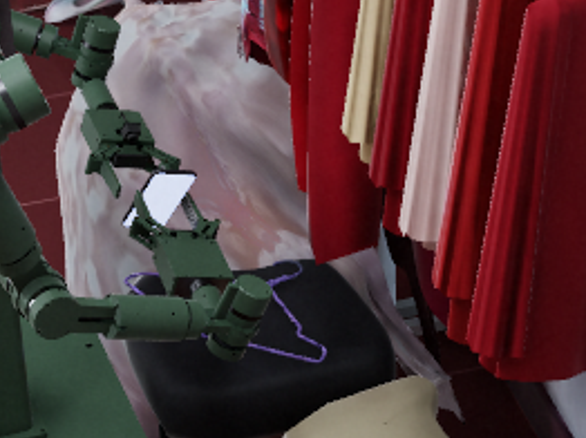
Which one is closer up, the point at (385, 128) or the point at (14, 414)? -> the point at (385, 128)
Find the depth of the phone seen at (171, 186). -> 3.85 m
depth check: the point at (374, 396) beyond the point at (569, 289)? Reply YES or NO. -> YES
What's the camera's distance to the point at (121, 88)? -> 4.24 m
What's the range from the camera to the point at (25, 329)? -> 4.22 m
